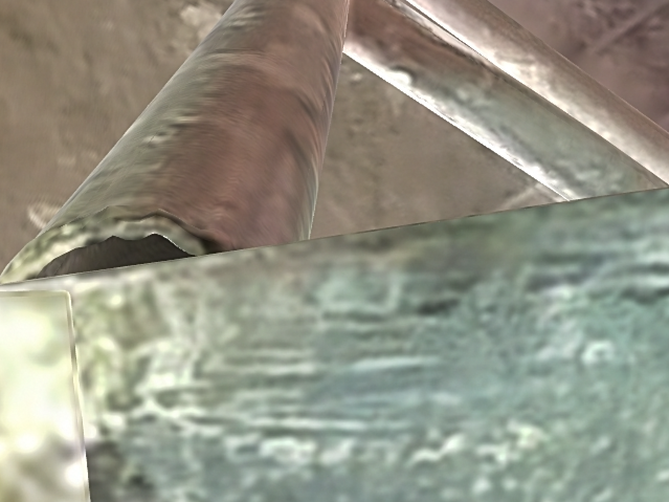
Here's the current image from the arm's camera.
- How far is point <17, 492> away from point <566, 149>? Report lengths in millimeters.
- Roughly 515 mm
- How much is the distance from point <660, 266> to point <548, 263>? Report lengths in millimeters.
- Roughly 11 mm
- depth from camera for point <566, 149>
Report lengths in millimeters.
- Roughly 621 mm
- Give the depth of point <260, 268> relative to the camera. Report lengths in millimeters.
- Roughly 126 mm
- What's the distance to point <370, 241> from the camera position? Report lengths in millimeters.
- Roughly 124 mm
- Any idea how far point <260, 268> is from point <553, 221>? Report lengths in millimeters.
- Roughly 29 mm
